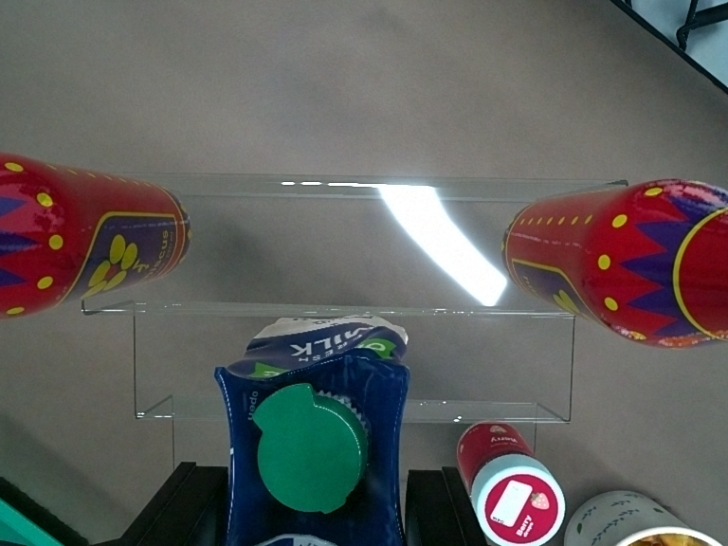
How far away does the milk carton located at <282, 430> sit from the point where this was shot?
14.7 centimetres
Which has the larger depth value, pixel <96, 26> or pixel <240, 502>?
Pixel <96, 26>
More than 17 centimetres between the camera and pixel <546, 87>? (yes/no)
Yes
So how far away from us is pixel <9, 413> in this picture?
43.5 centimetres
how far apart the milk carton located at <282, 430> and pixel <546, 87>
36.1 centimetres
